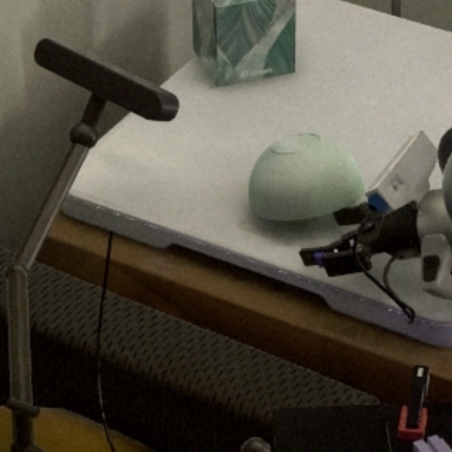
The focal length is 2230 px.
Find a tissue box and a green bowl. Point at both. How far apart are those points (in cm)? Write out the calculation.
Tissue box: pixel (223, 43), depth ≈ 304.0 cm
Green bowl: pixel (318, 171), depth ≈ 275.1 cm
Offset in the image plane ≈ 20.7 cm
Depth offset = 304.0 − 275.1 = 28.9 cm
Straight-line distance = √(offset in the image plane² + depth offset²) = √(20.7² + 28.9²) = 35.5 cm
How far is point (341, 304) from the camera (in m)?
2.713
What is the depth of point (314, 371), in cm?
273.6
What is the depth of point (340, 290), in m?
2.702
